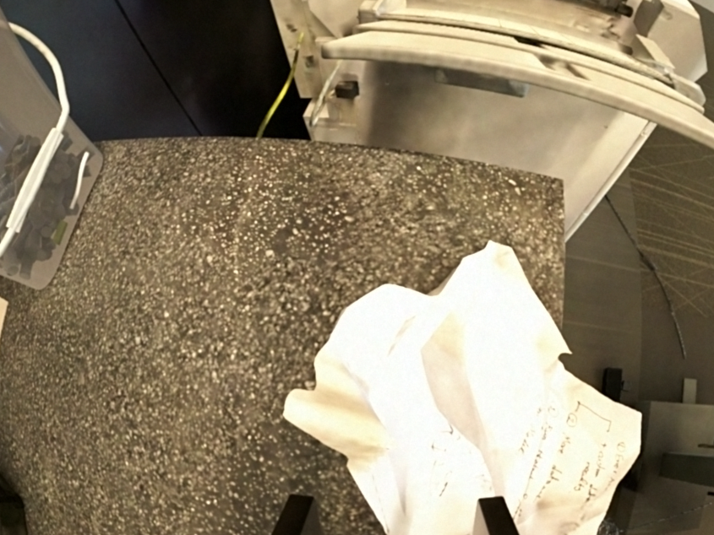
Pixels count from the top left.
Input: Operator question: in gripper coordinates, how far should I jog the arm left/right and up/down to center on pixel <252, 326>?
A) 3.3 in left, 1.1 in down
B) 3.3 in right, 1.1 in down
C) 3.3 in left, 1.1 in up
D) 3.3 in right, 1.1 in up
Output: C)
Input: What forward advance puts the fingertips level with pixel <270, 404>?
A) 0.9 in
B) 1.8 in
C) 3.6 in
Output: C)
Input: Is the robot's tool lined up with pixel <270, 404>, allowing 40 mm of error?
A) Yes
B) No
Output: B)
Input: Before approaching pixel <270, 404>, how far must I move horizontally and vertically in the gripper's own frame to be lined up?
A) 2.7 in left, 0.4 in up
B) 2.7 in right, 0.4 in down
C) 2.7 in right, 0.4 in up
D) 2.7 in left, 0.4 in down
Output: D)
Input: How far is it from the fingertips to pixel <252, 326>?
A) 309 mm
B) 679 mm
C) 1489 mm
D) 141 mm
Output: D)
